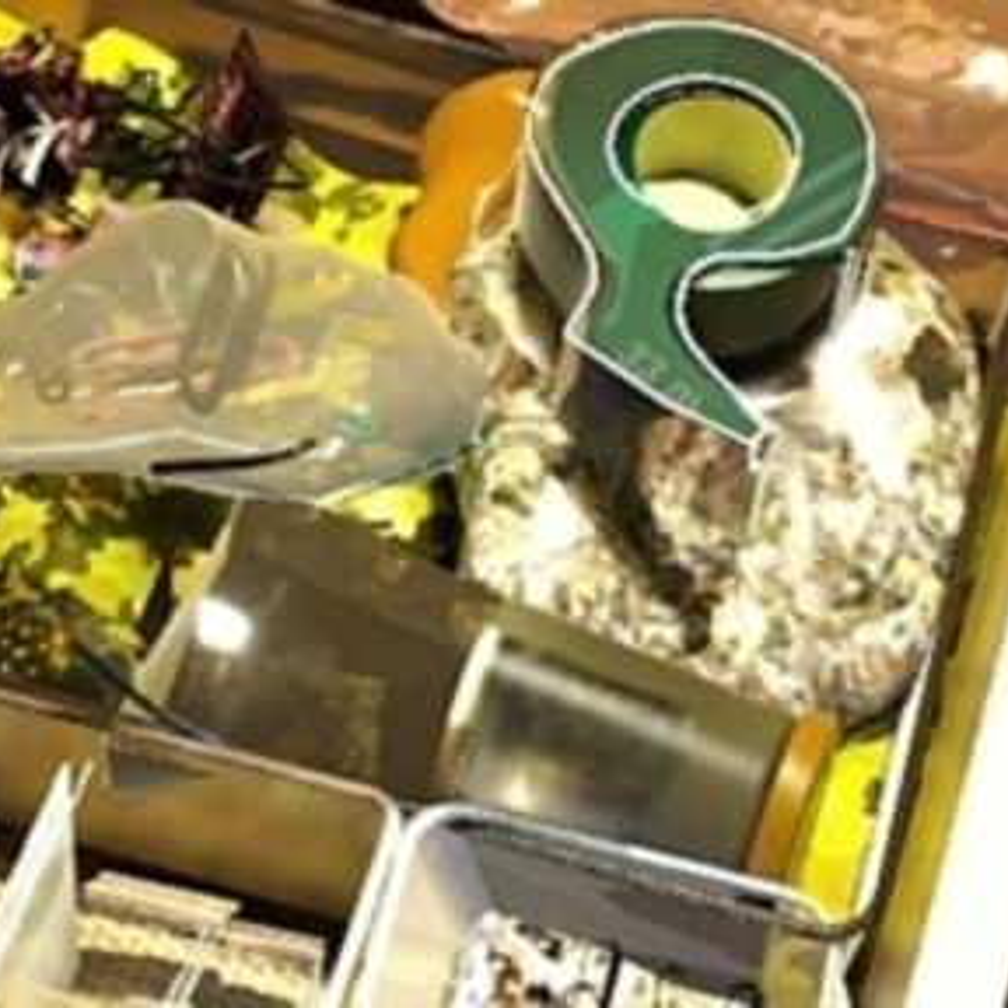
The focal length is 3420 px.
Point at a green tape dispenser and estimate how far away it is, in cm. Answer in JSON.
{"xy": [628, 155], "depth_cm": 58.0}
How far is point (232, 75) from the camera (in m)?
0.640
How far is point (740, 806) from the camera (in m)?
0.549
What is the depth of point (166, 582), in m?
0.600
